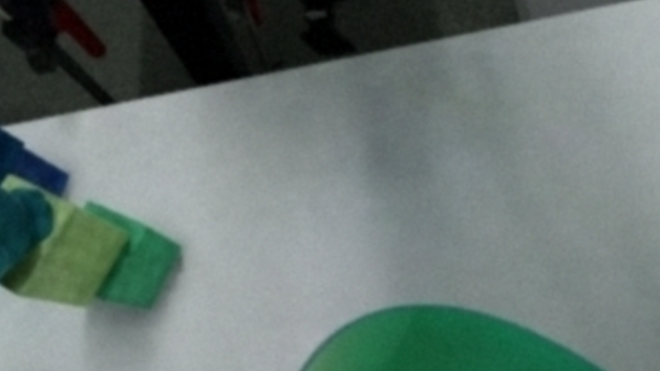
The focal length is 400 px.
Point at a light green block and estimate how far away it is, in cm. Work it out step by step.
Location: (76, 230)
Edge pixels: (23, 298), (68, 203)
Apparent span = sqrt((68 - 23)^2 + (298 - 203)^2) = 105 px
Physical span: about 5.4 cm
Distance from the camera = focal length * physical span / apparent span = 400 * 5.4 / 105 = 20.6 cm
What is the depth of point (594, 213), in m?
0.26
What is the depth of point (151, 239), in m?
0.27
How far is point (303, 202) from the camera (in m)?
0.31
